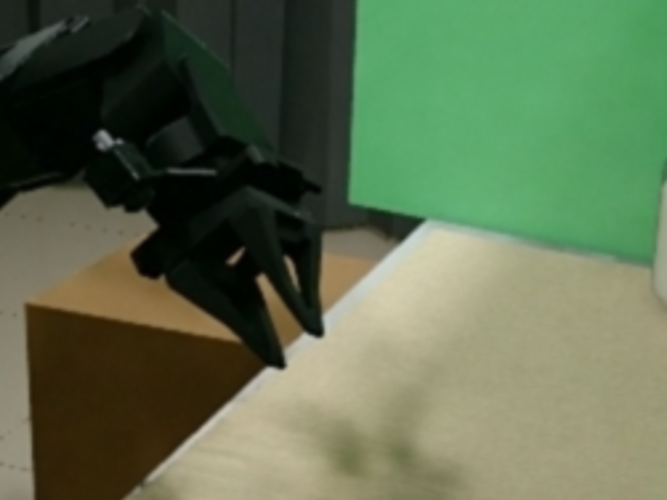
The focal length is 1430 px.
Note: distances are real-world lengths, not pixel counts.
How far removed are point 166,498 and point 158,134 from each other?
22.7cm

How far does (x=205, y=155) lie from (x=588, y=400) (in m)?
0.378

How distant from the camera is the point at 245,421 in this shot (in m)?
0.997

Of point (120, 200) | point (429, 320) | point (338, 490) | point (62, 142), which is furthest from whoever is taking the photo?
point (429, 320)

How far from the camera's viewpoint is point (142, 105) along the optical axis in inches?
33.65

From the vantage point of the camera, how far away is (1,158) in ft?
3.410

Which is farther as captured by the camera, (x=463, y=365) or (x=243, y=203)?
(x=463, y=365)

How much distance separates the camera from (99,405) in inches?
67.30

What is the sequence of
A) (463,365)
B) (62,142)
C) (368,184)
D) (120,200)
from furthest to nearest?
(368,184) → (463,365) → (62,142) → (120,200)

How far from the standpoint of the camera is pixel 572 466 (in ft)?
3.092

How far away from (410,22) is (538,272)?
0.945 feet

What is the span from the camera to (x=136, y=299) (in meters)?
1.724

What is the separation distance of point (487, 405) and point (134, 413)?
2.464 ft

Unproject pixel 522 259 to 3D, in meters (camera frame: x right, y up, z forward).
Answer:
(0.178, -0.009, 1.342)

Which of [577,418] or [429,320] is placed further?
[429,320]

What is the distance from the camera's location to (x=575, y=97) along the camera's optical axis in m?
1.339

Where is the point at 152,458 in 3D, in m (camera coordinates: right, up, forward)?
(-0.212, -0.246, 1.703)

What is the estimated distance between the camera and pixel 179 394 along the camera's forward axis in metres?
1.662

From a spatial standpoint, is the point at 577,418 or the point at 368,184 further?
the point at 368,184

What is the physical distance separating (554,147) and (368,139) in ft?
0.673

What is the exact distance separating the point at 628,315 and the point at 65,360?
0.758 m

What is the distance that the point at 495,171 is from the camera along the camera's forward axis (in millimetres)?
1402

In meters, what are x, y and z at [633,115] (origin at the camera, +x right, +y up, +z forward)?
(0.278, 0.125, 1.314)
